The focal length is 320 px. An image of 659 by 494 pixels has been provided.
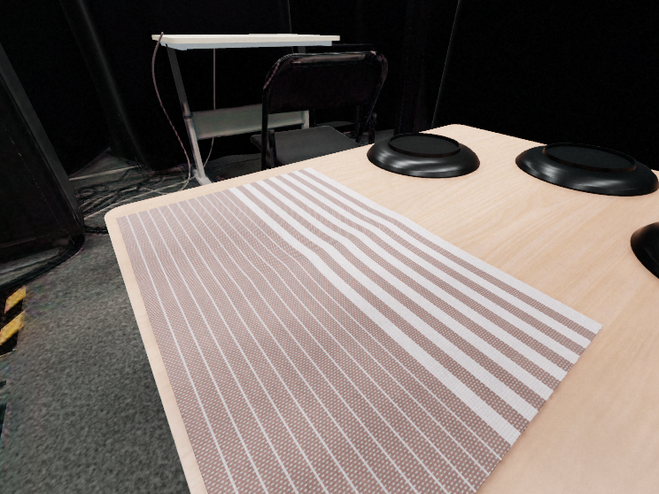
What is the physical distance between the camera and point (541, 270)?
325mm

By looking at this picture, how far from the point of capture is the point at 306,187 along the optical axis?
1.607ft

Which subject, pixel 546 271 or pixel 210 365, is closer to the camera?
pixel 210 365

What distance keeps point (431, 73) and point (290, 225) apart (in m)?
1.752

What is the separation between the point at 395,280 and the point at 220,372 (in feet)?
0.571

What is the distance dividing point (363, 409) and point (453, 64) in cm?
176.9

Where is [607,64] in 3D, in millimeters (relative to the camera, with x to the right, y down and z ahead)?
(944, -622, 1056)

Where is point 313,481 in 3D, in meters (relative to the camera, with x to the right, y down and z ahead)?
(-0.009, 0.128, 0.174)

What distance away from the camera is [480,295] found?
292mm

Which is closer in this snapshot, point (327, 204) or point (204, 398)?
point (204, 398)

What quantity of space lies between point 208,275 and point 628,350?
0.365 meters

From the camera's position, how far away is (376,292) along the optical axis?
0.971 ft

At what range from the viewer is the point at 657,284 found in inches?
12.05

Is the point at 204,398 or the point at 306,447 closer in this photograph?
the point at 306,447

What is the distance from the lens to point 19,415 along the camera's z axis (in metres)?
0.777

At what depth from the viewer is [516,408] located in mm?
206

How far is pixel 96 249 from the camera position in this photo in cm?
134.6
